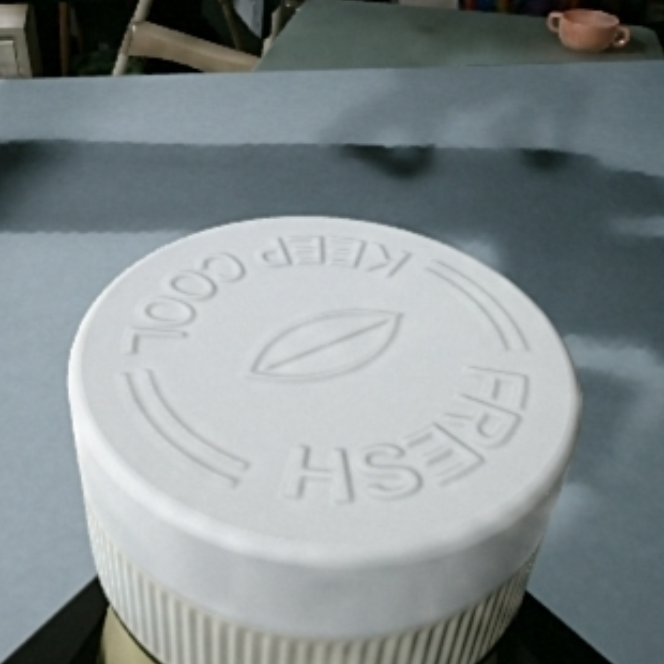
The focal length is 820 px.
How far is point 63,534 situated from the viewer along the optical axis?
0.971 ft

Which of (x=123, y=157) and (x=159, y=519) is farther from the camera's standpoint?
(x=123, y=157)

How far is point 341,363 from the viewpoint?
64mm

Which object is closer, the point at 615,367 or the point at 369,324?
the point at 369,324

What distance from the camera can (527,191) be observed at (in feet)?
1.740

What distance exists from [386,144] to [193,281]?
520 mm

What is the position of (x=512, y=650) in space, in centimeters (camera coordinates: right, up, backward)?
(1.8, -3.1, -8.5)

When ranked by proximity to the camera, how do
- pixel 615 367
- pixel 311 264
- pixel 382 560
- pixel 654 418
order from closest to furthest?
pixel 382 560 < pixel 311 264 < pixel 654 418 < pixel 615 367

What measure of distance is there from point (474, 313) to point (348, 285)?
11 mm

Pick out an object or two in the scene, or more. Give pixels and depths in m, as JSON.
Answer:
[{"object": "pink cup", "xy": [581, 33], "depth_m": 1.517}]

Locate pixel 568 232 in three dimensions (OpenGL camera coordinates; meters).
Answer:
(0.140, 0.060, -0.493)

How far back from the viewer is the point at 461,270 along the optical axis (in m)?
0.075

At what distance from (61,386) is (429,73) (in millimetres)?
459

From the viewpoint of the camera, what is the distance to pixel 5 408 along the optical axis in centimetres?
34.3

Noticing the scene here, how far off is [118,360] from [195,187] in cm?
45.7

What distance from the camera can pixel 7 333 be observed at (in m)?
0.381

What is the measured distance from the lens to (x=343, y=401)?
0.200 feet

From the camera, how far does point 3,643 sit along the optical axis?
10.32 inches
